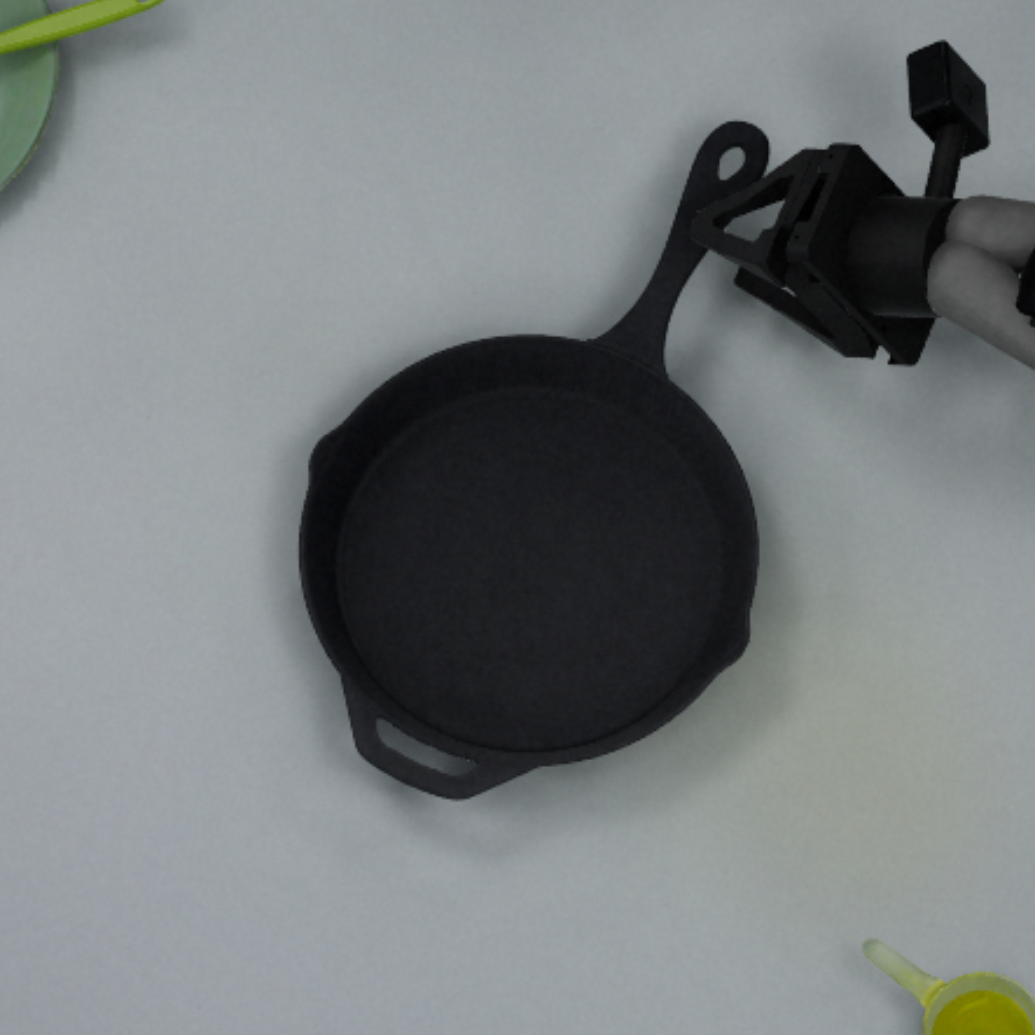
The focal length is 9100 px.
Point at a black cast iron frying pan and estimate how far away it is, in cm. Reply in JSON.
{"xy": [592, 512], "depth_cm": 435.1}
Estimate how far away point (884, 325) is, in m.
4.299
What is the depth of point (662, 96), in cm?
443.5
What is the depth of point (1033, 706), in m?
4.325
